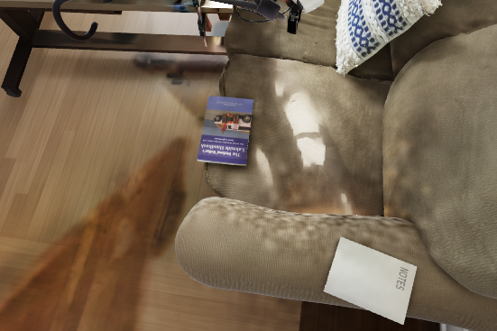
(1) Before the grasp: does the white notepad fit within a 230 millimeters grip aperture? Yes or no?
Solution: Yes.
(2) Before the grasp: does the book at 227,121 fit within a 90 millimeters grip aperture? Yes or no?
Solution: No.
(3) Can u tell how long the book at 227,121 is
Solution: 232 millimeters.
(4) Estimate the distance from the camera to the white notepad.
Solution: 910 millimeters.
(5) Could you tell me how long the white notepad is in the real world?
Solution: 186 millimeters.
